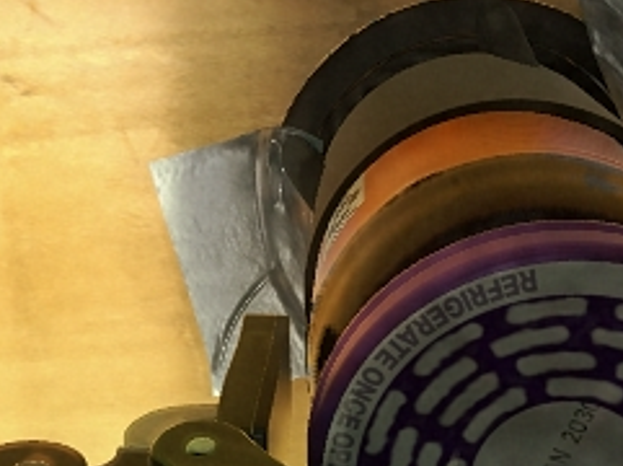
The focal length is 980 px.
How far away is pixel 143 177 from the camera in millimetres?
258

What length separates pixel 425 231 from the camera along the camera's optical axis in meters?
0.14

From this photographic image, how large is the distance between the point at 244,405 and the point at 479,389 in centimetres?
3.1

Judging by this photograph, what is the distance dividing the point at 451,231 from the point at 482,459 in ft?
0.10

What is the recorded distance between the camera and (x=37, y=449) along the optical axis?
0.11 meters

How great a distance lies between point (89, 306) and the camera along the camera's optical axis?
27.1 cm

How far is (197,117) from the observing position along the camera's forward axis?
253mm

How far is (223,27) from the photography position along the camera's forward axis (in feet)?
0.81

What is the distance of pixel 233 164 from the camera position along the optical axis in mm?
256

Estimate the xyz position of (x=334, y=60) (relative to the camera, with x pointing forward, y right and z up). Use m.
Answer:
(0.243, 0.006, 0.043)

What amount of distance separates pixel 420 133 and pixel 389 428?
70 millimetres

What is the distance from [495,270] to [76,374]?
186 mm

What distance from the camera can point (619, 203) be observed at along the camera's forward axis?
13.7 cm

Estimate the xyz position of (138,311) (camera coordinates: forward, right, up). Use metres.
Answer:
(0.270, -0.048, -0.022)

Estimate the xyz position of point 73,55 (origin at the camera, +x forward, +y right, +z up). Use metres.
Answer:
(0.250, -0.061, 0.045)

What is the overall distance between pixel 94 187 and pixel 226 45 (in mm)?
52

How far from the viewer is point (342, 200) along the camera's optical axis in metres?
0.18
